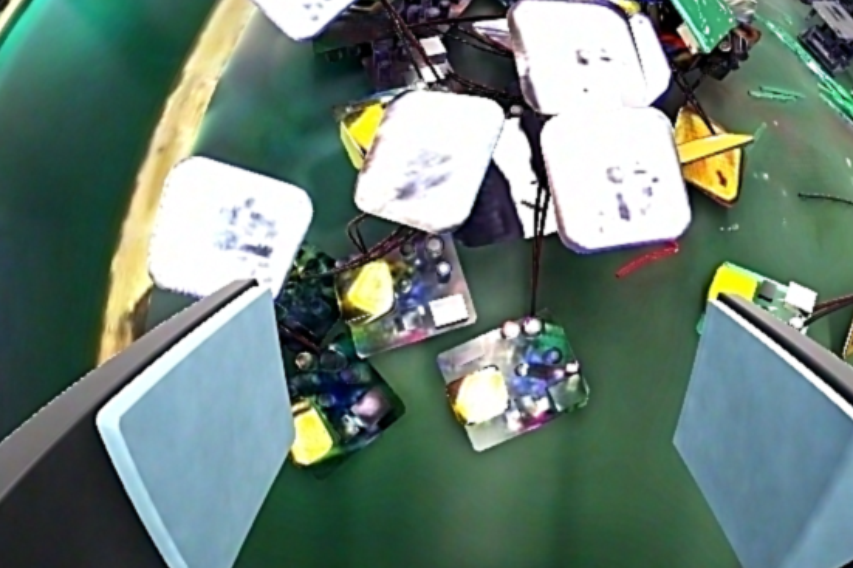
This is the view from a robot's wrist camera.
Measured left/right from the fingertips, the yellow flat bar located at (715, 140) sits 9.0 cm right.
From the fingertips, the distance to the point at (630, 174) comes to 7.8 cm.
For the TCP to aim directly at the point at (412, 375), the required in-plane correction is 2.7 cm left and 4.9 cm down.
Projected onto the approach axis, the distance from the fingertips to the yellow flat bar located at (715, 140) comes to 10.0 cm.
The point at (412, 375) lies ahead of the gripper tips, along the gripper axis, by 9.1 cm.
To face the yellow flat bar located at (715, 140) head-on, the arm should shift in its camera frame up.
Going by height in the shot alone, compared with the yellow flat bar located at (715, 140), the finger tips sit lower.
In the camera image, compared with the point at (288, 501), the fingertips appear higher.
